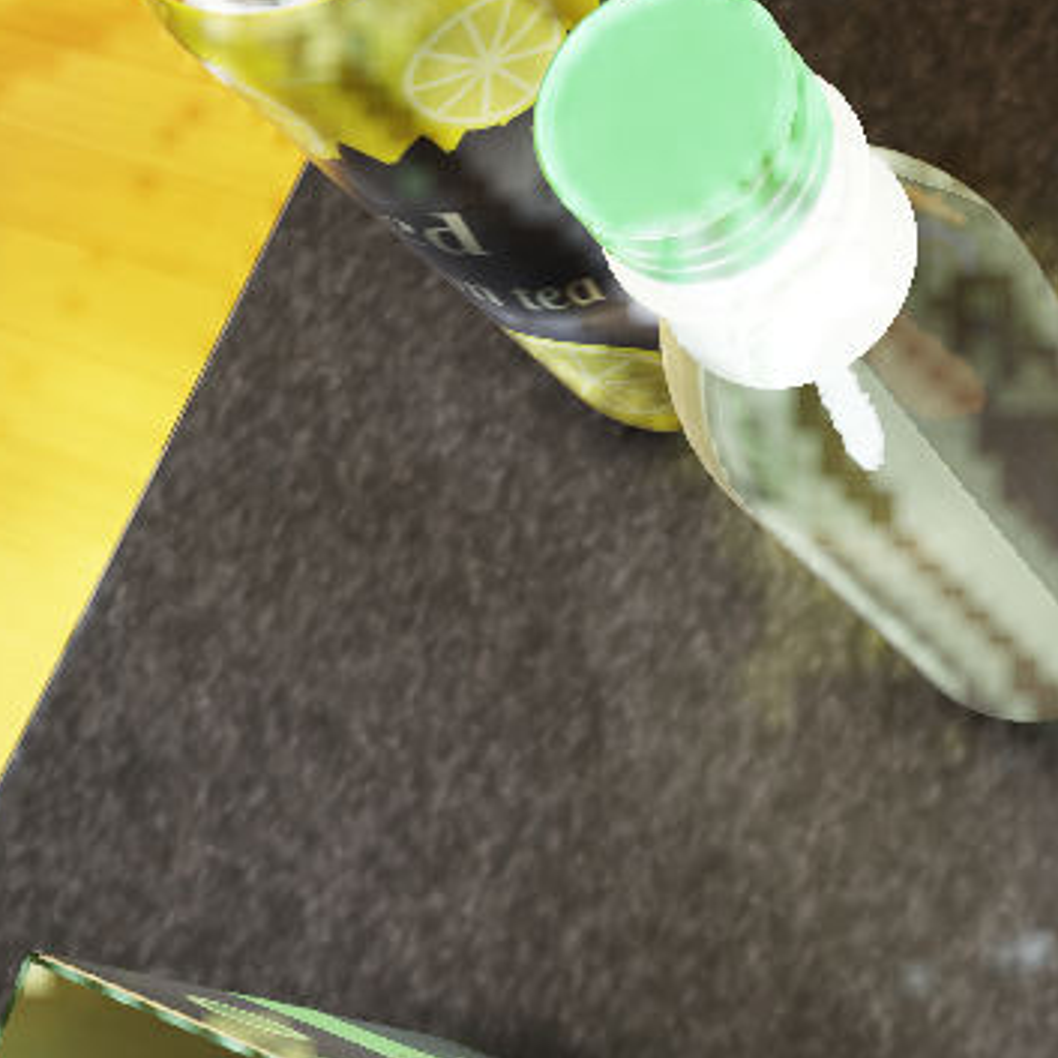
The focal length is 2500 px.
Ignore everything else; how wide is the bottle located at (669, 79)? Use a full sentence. The width of the bottle located at (669, 79) is 0.026 m.
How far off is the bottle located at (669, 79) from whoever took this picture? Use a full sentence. Relative to the camera, the bottle located at (669, 79) sits at a depth of 0.242 m.
